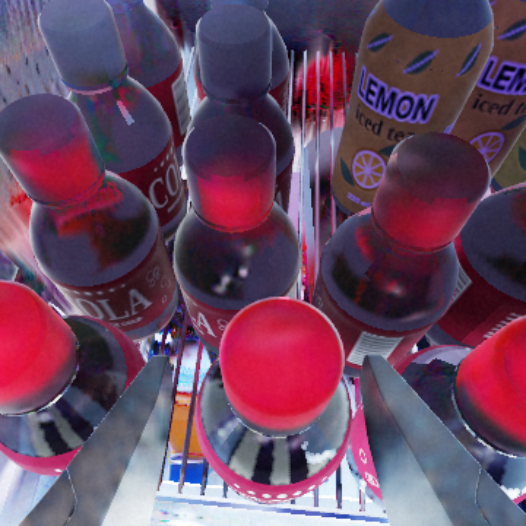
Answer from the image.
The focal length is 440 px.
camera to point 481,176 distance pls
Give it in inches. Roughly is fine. 5 inches.
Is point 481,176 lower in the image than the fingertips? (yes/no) No.
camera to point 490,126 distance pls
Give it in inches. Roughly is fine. 9 inches.
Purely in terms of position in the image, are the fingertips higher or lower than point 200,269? Lower.
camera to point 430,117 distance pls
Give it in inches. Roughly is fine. 7 inches.
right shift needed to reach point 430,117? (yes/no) Yes.
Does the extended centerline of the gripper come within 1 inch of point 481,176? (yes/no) No.
